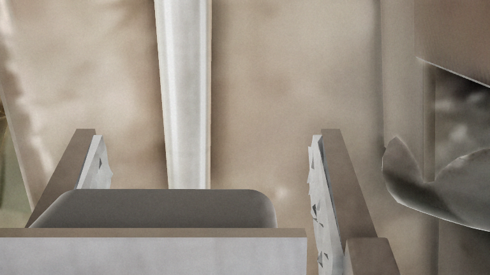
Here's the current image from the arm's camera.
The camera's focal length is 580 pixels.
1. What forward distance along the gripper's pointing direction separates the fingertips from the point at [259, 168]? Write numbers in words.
Two centimetres
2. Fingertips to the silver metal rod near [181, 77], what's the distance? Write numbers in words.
Two centimetres
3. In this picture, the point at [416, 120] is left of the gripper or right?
Right
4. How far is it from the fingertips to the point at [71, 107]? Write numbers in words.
Four centimetres
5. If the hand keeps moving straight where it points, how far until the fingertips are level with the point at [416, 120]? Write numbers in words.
One centimetre
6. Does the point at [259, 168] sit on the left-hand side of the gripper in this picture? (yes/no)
No
